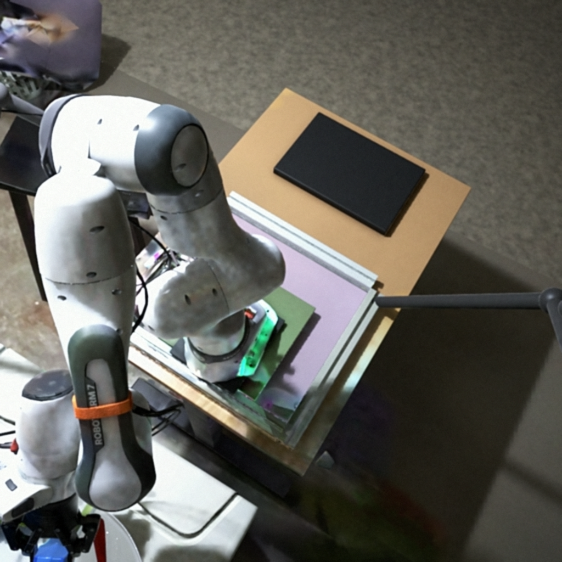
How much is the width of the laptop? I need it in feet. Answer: 1.1 ft.
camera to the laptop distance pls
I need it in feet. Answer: 5.0 ft.
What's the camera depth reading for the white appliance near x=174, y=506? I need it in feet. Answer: 3.5 ft.
